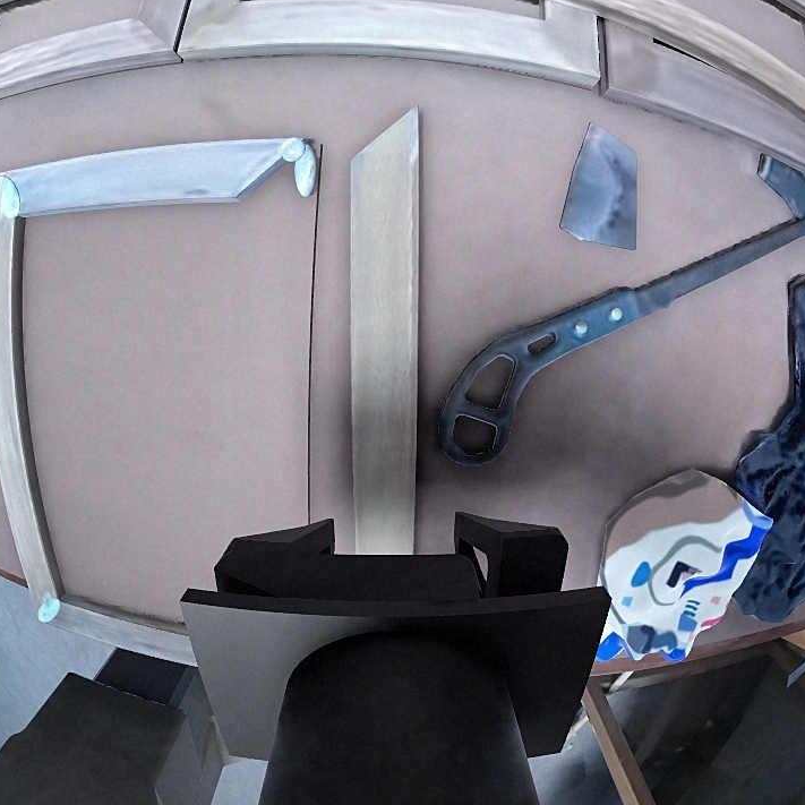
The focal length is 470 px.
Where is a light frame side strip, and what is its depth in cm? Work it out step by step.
Pixel: (373, 170)
Opposite edges: (350, 329), (417, 329)
Size in the image = 417 - 350 = 67 px
Actual size ≈ 2.9 cm
Depth = focal length × actual size / size in the image = 470 × 2.9 / 67 = 20.3 cm
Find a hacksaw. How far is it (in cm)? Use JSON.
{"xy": [574, 326], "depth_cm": 20.7}
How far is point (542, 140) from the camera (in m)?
0.200
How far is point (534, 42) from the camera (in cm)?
17.6
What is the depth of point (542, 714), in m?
0.099
